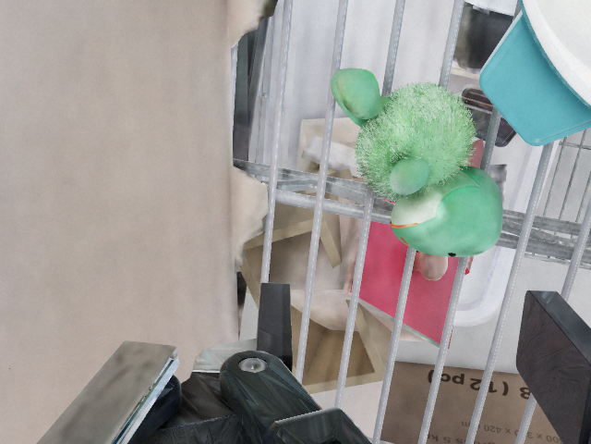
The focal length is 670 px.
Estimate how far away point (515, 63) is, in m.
0.18
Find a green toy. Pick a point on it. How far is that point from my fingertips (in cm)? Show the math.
Where the fingertips would meet: at (402, 316), depth ≈ 17.1 cm
Green toy: at (413, 163), depth ≈ 21.8 cm
Forward = object depth − fingertip depth = 21.8 − 17.1 = 4.7 cm
Right of the fingertips ≈ 1.1 cm
Down from the fingertips ≈ -4.3 cm
Total distance = √(forward² + right² + down²) = √(4.7² + 1.1² + (-4.3)²) = 6.5 cm
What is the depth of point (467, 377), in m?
1.09
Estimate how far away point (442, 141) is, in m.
0.22
